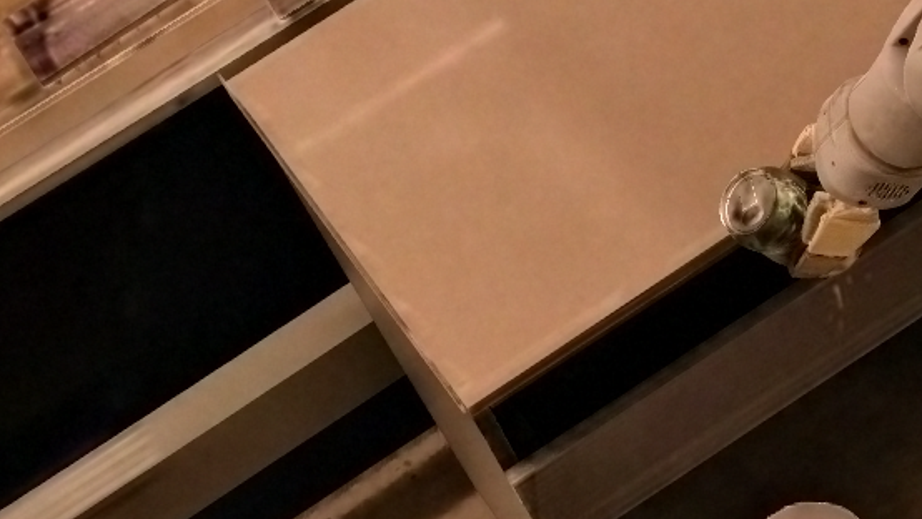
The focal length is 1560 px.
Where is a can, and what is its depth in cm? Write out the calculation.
Location: (764, 218)
Edge pixels: (747, 247), (786, 169)
Span in pixels = √((786 − 747)² + (247 − 169)²) = 87 px
Real span ≈ 6.7 cm
Distance from the camera = focal length × real span ÷ span in pixels = 1560 × 6.7 ÷ 87 = 120.1 cm
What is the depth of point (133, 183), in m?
1.93
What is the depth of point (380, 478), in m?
2.48
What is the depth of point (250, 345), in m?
2.19
